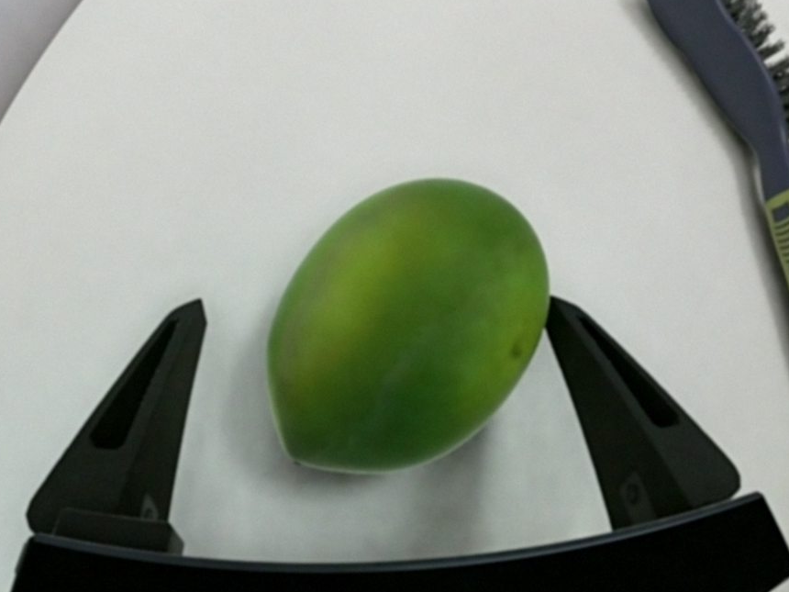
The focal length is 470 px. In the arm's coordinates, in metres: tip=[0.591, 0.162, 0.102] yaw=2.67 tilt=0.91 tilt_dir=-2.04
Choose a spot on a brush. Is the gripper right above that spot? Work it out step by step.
Brush: pixel (729, 83)
Spot straight below the gripper: (372, 336)
Offset right in the image ≈ 0.193 m
Offset up in the image ≈ 0.123 m
Image right, in the arm's axes = (cos(yaw), sin(yaw)) = (cos(2.67), sin(2.67)) = (-0.891, 0.454)
Image up, in the arm's axes = (-sin(yaw), cos(yaw)) = (-0.454, -0.891)
Move = offset right × image right + offset up × image up = 0.193 × (-0.891, 0.454) + 0.123 × (-0.454, -0.891) = (-0.228, -0.022) m
Goal = tip + move = (0.591, 0.162) + (-0.228, -0.022) = (0.363, 0.140) m
Distance to move = √((-0.228)² + (-0.022)²) = 0.229 m
Lined up (within 0.02 m)? 0.229 ≥ 0.02, so no
